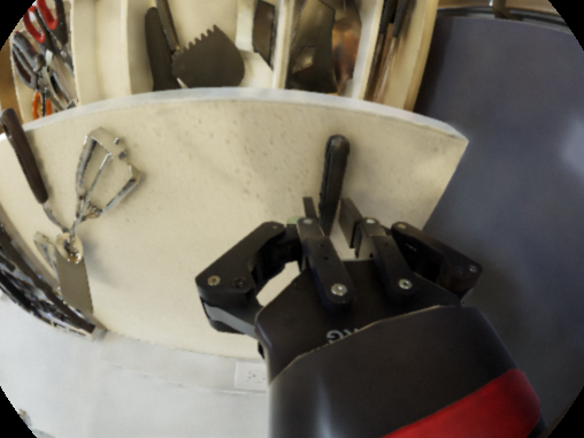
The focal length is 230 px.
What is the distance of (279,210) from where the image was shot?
0.651 feet

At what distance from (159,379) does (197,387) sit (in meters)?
0.117

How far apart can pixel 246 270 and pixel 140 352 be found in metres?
0.698

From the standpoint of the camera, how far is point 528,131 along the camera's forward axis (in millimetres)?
86

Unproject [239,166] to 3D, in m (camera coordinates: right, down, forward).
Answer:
(-0.039, -0.040, 0.168)

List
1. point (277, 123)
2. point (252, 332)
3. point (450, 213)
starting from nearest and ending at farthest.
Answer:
point (252, 332)
point (277, 123)
point (450, 213)

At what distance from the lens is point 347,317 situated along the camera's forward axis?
0.071 metres

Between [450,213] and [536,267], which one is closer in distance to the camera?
[536,267]

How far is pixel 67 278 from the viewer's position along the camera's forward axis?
221 mm

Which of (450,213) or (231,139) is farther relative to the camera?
(450,213)

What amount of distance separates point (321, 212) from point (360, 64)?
0.583 ft

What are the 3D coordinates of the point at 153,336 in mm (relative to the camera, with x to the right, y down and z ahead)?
(-362, 306, 477)

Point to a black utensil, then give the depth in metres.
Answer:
(154, 31), 0.184 metres

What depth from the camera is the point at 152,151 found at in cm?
15.4

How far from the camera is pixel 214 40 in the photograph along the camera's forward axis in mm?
197

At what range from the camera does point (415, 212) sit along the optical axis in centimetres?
20.1

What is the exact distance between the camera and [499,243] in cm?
11.6

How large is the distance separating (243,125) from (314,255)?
10.4cm
